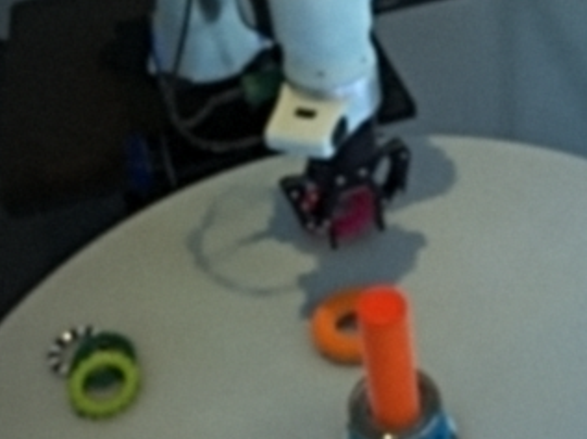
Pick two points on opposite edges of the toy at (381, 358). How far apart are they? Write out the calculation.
Actual span ≈ 3.9 cm
Edge pixels: (365, 361), (412, 354)
Apparent span = √((412 − 365)² + (361 − 354)²) = 48 px
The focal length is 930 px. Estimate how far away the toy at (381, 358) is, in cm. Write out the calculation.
Depth = focal length × actual span ÷ apparent span = 930 × 3.9 ÷ 48 = 75.6 cm
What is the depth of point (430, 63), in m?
2.357
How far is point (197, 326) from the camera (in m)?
0.990
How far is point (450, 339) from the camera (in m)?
0.948
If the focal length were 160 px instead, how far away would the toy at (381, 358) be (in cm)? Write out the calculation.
Depth = focal length × actual span ÷ apparent span = 160 × 3.9 ÷ 48 = 13.0 cm
